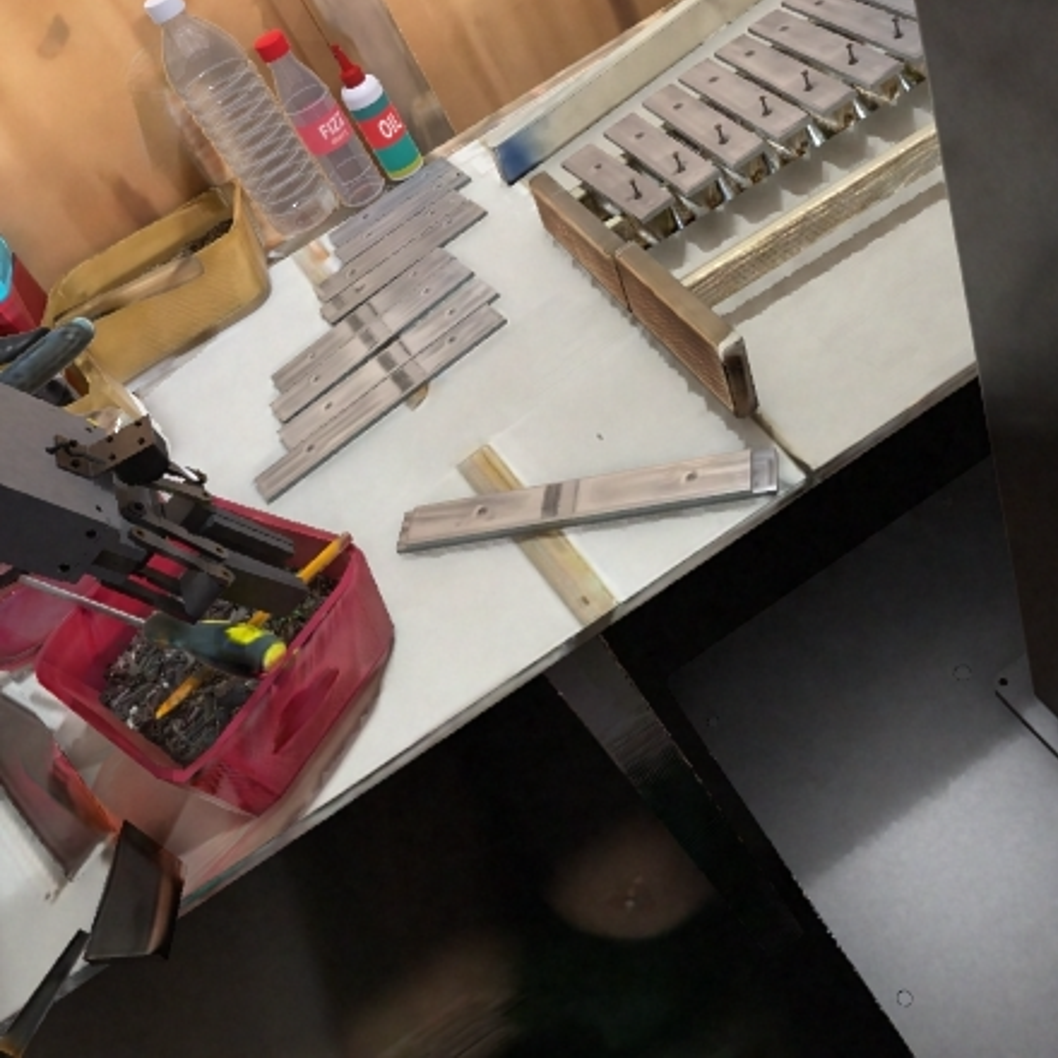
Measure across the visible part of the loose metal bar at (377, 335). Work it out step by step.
Physical span ≈ 19.8 cm
Edge pixels: (276, 415), (465, 267)
Span in pixels = √((465 - 276)² + (415 - 267)²) = 240 px
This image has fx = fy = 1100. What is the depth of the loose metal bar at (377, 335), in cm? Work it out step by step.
Depth = focal length × physical span / span in pixels = 1100 × 19.8 / 240 = 90.8 cm
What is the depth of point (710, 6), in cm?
103.3
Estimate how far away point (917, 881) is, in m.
0.741
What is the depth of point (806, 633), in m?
0.895
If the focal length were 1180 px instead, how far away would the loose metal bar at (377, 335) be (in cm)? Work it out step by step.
Depth = focal length × physical span / span in pixels = 1180 × 19.8 / 240 = 97.3 cm
